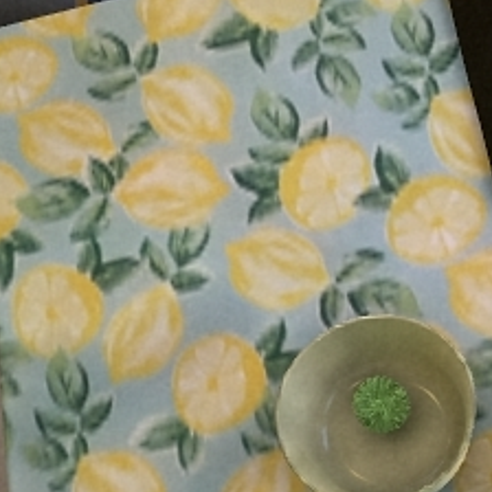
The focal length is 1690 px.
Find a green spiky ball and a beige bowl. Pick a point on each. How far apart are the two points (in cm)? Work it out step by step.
Green spiky ball: pixel (370, 398), depth ≈ 124.1 cm
Beige bowl: pixel (352, 473), depth ≈ 126.2 cm
Offset across the image ≈ 5.8 cm
Depth offset = 126.2 − 124.1 = 2.1 cm
Straight-line distance = √(offset across the image² + depth offset²) = √(5.8² + 2.1²) = 6.2 cm
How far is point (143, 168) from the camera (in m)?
1.386
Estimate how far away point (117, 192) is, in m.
1.383
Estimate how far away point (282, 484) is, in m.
1.278
